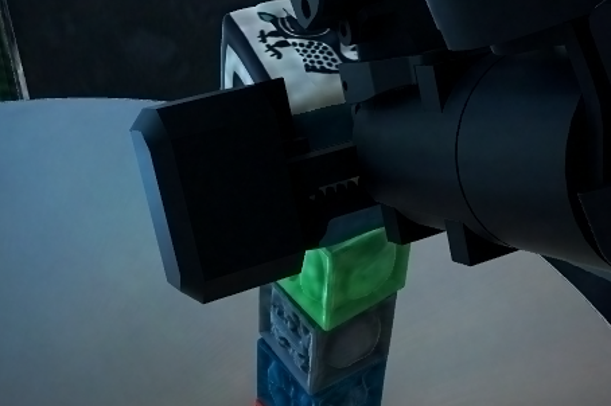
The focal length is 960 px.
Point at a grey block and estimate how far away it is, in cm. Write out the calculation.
Location: (318, 369)
Edges: (261, 335), (390, 346)
Span in the image = √((390 − 261)² + (346 − 335)²) = 129 px
Real span ≈ 7.4 cm
Distance = focal length × real span / span in the image = 960 × 7.4 / 129 = 55.1 cm
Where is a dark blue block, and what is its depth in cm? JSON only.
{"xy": [277, 383], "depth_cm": 55.4}
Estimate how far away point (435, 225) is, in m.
0.290
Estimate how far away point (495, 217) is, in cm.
24.3
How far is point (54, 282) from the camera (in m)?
0.729
